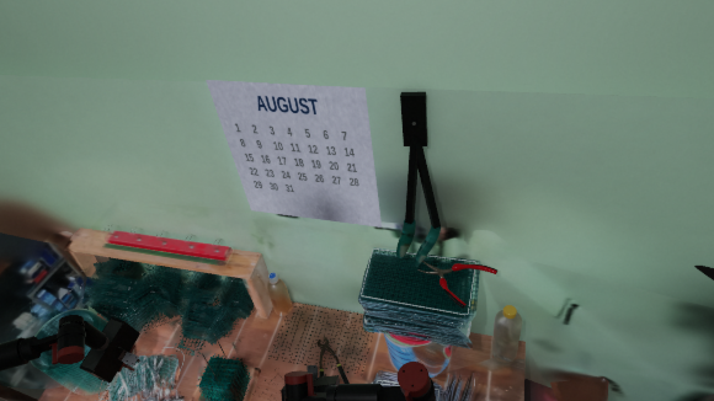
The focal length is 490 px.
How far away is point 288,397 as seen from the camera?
3.561ft

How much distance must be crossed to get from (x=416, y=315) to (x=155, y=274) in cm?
95.4

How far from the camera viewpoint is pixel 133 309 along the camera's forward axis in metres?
1.571

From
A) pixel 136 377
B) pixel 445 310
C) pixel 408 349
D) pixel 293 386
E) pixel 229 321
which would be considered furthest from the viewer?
pixel 229 321

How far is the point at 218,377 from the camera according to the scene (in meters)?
1.318

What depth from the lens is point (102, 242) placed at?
1.633 meters

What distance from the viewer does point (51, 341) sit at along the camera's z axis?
1091mm

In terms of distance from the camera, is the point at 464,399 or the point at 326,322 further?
the point at 326,322

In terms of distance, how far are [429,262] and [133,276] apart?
0.989 meters

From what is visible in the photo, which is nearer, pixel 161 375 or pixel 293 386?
pixel 293 386

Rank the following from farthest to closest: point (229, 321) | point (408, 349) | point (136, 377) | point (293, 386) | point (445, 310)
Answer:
point (229, 321) → point (136, 377) → point (408, 349) → point (445, 310) → point (293, 386)

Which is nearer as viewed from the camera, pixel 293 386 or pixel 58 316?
pixel 293 386

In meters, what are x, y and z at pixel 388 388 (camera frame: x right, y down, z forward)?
(0.068, 0.406, 1.061)

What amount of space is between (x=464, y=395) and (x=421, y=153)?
2.346 ft

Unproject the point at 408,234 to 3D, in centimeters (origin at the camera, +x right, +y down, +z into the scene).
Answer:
(12.1, 8.0, 116.7)

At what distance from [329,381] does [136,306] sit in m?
0.724

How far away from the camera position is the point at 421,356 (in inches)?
50.27

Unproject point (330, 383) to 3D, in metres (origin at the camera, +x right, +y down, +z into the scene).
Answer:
(-0.067, 0.465, 1.247)

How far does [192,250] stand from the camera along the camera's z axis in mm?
1496

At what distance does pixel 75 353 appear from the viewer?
107.4 centimetres

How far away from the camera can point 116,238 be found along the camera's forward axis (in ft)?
5.187

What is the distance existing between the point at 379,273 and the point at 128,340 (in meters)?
0.691

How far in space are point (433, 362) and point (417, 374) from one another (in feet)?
1.224
